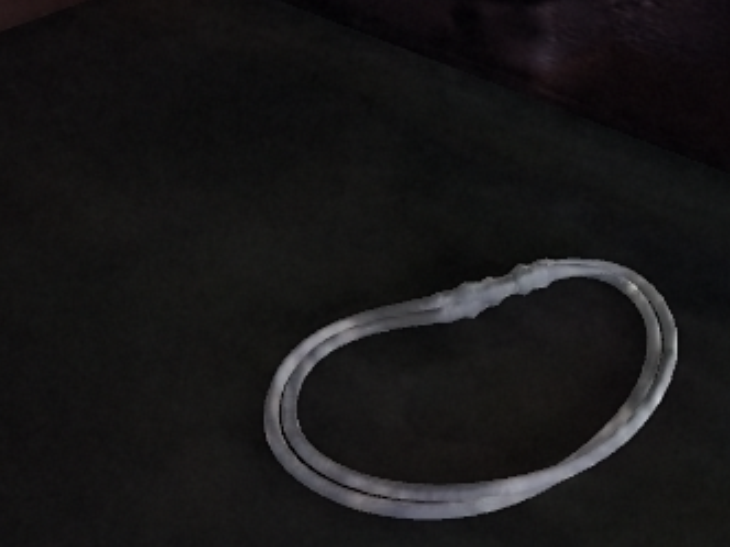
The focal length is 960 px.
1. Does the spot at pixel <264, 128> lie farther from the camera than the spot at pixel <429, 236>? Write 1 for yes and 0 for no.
1
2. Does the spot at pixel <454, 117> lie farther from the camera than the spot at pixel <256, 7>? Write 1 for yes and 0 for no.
0
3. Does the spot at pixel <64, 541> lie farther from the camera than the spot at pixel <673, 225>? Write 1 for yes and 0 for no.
0
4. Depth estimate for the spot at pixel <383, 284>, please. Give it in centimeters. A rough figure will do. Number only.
15
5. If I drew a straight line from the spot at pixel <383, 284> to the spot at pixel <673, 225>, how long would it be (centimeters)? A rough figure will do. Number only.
5
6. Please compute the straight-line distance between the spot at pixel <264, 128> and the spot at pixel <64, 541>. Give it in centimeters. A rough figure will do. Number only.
9
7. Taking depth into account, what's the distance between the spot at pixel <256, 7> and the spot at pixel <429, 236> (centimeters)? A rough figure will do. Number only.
10
